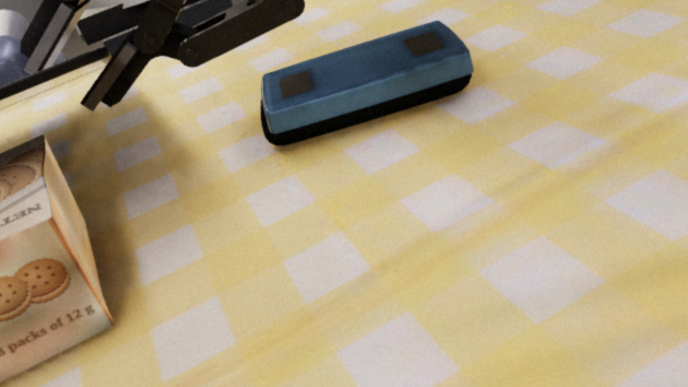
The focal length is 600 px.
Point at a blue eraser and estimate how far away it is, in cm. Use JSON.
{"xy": [375, 70], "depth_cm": 30.5}
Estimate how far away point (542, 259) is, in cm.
19.6
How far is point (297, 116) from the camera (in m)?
0.298
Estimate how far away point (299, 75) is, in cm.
32.6
